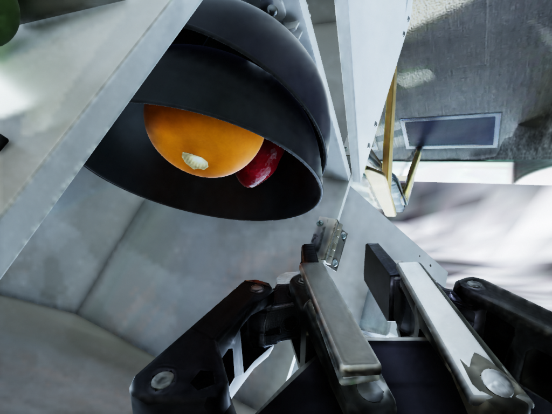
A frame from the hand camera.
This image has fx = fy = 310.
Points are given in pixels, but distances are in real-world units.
The point at (366, 394) lies at a distance from the point at (17, 350) of about 7.7 inches.
The point at (322, 406) has a depth from the camera of 2.8 inches.
Of the point at (157, 393) and the point at (127, 289), nearest the camera position is the point at (157, 393).
The distance from the camera to the point at (366, 394) is 2.6 inches.
